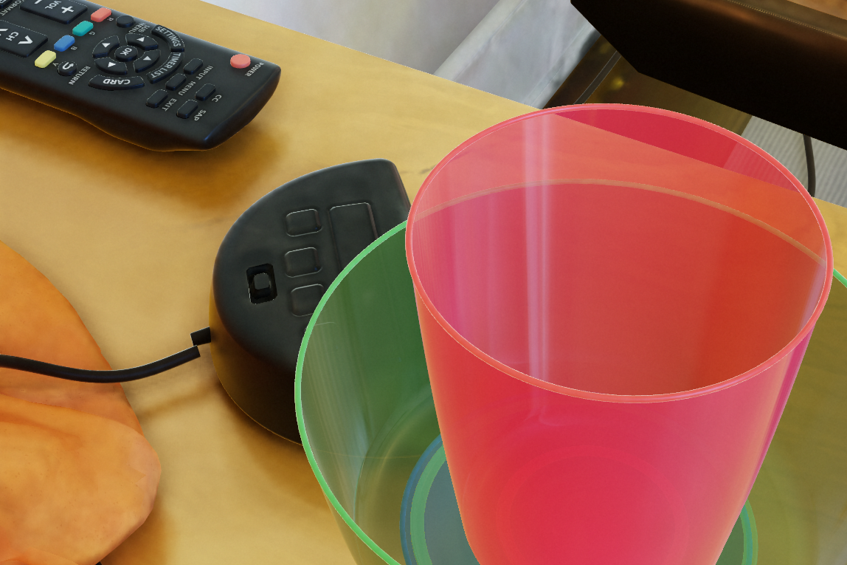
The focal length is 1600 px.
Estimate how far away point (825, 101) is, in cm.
75.4
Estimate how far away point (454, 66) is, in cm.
160.3
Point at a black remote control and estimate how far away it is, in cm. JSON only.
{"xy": [208, 83], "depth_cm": 56.4}
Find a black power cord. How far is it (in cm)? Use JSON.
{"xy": [60, 371], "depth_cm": 46.2}
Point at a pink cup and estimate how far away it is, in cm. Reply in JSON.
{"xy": [596, 367], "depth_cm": 35.2}
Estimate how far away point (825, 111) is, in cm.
75.8
